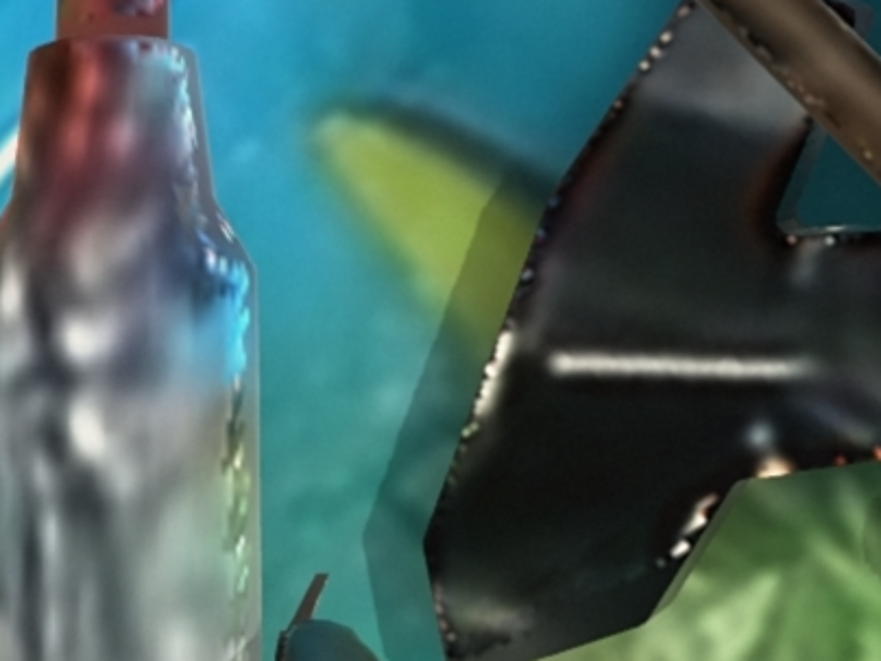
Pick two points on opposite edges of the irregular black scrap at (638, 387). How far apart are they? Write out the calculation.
Physical size ≈ 3.7 cm
Edge pixels: (432, 595), (802, 224)
Apparent size = √((802 − 432)² + (595 − 224)²) = 524 px
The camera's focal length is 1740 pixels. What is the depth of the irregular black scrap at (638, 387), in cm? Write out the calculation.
Depth = focal length × physical size ÷ apparent size = 1740 × 3.7 ÷ 524 = 12.3 cm
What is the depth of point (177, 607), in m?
0.092
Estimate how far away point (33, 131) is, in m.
0.098
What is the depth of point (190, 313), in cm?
9.4
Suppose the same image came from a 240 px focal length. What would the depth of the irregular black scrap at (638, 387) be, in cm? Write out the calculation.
Depth = focal length × physical size ÷ apparent size = 240 × 3.7 ÷ 524 = 1.7 cm
